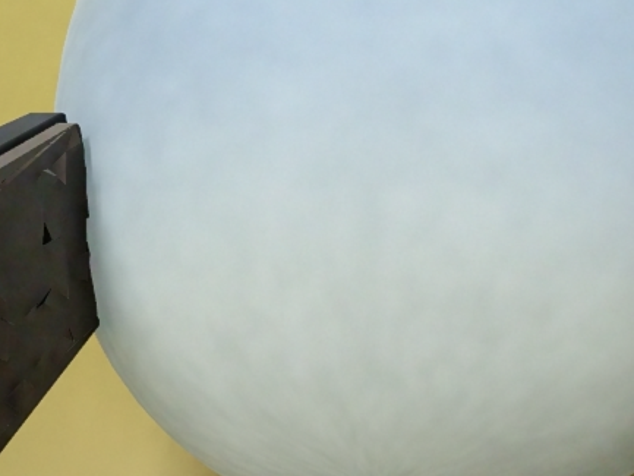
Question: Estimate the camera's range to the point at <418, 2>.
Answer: 62 mm

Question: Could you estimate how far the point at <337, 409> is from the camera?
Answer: 69 mm

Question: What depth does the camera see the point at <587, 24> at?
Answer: 59 mm

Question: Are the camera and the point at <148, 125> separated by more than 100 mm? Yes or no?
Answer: no

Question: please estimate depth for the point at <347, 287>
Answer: 63 mm

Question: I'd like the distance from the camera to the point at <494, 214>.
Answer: 59 mm

